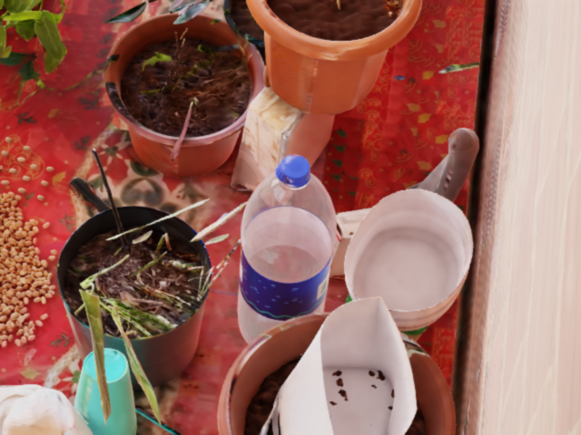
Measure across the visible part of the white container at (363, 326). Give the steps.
Actual size ≈ 12.0 cm
Edges: (295, 366), (411, 366)
Size in pixels = 411 - 295 = 116 px
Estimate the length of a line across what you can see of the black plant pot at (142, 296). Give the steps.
Actual size ≈ 16.3 cm
Edges: (57, 272), (201, 322)
Size in pixels = sqrt((201 - 57)^2 + (322 - 272)^2) = 152 px
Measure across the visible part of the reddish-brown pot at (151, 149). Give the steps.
Actual size ≈ 18.6 cm
Edges: (141, 160), (213, 17)
Size in pixels = sqrt((213 - 141)^2 + (160 - 17)^2) = 160 px
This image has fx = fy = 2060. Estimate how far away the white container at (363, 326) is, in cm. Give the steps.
Distance from the camera = focal length * actual size / size in pixels = 2060 * 12.0 / 116 = 213.1 cm
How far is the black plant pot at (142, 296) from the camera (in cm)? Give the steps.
Distance from the camera = focal length * actual size / size in pixels = 2060 * 16.3 / 152 = 220.9 cm
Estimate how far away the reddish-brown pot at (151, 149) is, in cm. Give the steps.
Distance from the camera = focal length * actual size / size in pixels = 2060 * 18.6 / 160 = 239.5 cm
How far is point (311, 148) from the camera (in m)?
2.377
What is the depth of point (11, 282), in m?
2.325
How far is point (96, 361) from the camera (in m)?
2.079
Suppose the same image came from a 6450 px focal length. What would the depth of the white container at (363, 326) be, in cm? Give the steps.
Distance from the camera = focal length * actual size / size in pixels = 6450 * 12.0 / 116 = 667.2 cm
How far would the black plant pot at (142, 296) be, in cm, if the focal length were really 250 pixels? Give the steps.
Distance from the camera = focal length * actual size / size in pixels = 250 * 16.3 / 152 = 26.8 cm
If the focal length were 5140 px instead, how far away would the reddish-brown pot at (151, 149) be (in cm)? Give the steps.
Distance from the camera = focal length * actual size / size in pixels = 5140 * 18.6 / 160 = 597.5 cm
